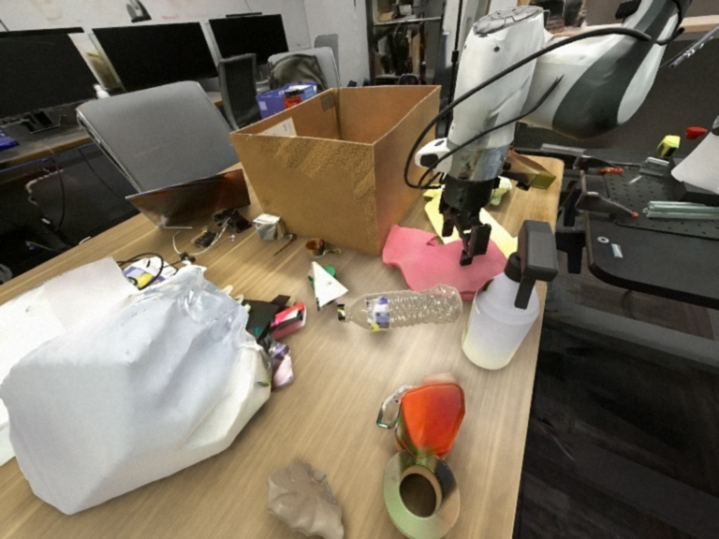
Distance from camera: which is greater, the white plastic bag at (132, 392) or the spray bottle at (517, 312)? The spray bottle.
Which sits closer to the camera, the spot at pixel (185, 315) or the clear plastic bottle at (403, 301), in this frame? The spot at pixel (185, 315).
Does the camera see the spot at pixel (536, 311) from a shorter distance than the brown cardboard box at (344, 179)? Yep.
Tell me which of the spot at pixel (494, 224) and the spot at pixel (188, 162) sits nearer to the lens. The spot at pixel (494, 224).
In this picture, how far from the camera is the spot at pixel (462, 386)? Roughly is fine. 40 cm.
is the spot at pixel (585, 133) closer than 10 cm to the camera Nope.
Tell me the distance between the camera and the spot at pixel (285, 192). Roughly is fine. 64 cm.
